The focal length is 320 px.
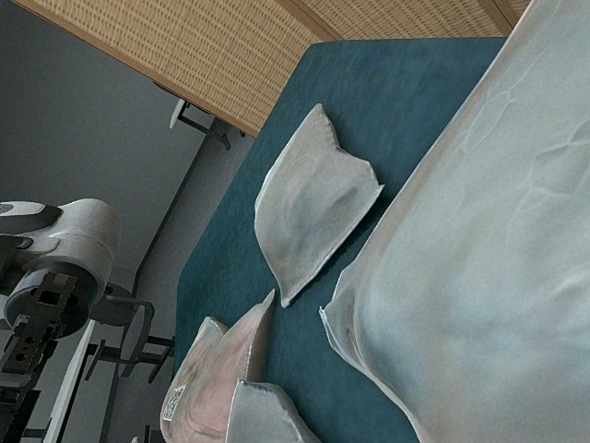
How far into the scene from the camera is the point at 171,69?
117.3cm

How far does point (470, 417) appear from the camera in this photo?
0.492ft

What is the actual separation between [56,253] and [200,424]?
0.26m

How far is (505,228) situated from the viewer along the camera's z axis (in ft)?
0.53

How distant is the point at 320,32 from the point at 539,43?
1.10 meters

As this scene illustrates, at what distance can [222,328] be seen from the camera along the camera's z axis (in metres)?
0.49

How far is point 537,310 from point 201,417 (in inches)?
14.51

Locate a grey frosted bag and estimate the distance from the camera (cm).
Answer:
(311, 184), 38.7 cm

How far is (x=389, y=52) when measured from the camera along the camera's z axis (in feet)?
1.37

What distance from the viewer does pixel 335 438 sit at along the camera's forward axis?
266mm

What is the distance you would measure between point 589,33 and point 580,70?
28 mm

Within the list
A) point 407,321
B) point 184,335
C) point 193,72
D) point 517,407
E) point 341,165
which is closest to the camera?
point 517,407

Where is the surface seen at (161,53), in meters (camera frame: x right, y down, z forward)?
(-0.476, -0.601, 1.132)

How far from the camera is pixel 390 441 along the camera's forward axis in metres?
0.23

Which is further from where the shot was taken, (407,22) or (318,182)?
(407,22)

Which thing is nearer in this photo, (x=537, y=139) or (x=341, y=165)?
(x=537, y=139)

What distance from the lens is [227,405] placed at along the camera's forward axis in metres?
0.36

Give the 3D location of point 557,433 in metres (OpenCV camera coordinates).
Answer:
(0.109, 0.088, 0.131)
